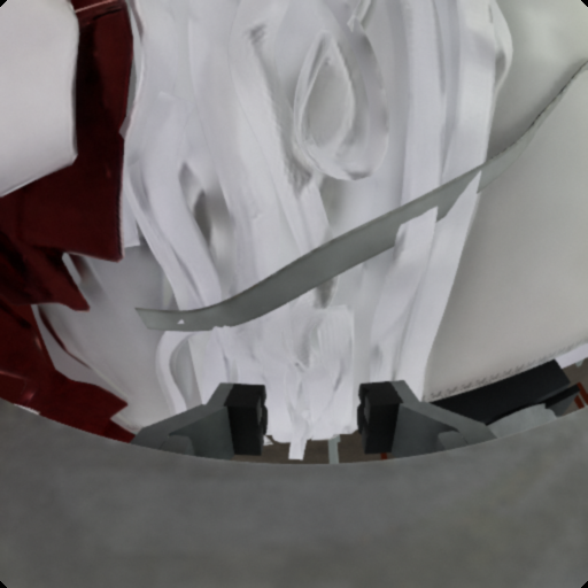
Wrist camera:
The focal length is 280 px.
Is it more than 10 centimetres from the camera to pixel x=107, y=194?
no
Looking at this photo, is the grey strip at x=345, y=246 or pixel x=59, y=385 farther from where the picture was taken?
Pixel x=59, y=385.
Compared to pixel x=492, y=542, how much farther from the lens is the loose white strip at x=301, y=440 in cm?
11.8 centimetres.
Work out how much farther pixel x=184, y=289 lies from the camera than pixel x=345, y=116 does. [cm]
Estimated 3.4 centimetres.
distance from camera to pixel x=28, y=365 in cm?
7.6 centimetres or so.
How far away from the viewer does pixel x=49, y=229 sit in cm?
6.3 centimetres.
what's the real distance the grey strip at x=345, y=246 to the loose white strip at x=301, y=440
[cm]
Straight line: 11.2 centimetres.
